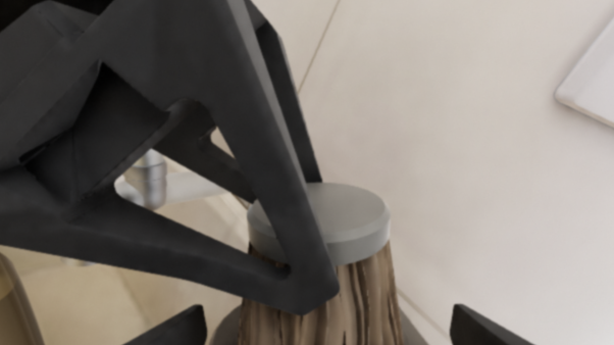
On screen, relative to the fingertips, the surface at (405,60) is higher.
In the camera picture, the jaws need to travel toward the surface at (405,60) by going up.
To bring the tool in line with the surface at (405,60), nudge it right.
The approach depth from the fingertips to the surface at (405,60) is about 154 millimetres.
